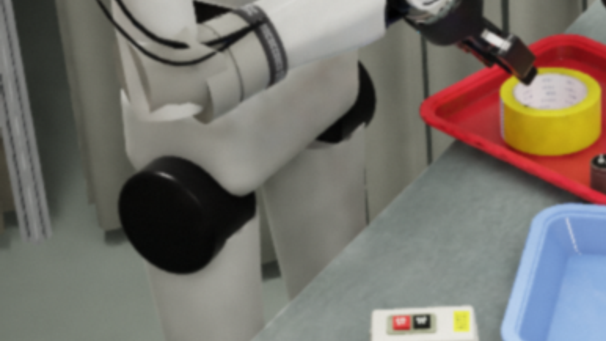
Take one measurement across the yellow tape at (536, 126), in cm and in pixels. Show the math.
Real span ~ 10.8 cm
Opposite edges: (501, 111), (601, 111)
Span in pixels = 601 - 501 = 100 px
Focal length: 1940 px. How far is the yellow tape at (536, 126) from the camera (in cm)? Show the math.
Depth = focal length * real span / span in pixels = 1940 * 10.8 / 100 = 209.5 cm
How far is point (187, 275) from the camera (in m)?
2.08
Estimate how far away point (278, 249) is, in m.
2.33
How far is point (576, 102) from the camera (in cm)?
208.8
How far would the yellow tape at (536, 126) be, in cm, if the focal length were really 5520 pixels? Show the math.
Depth = focal length * real span / span in pixels = 5520 * 10.8 / 100 = 596.2 cm
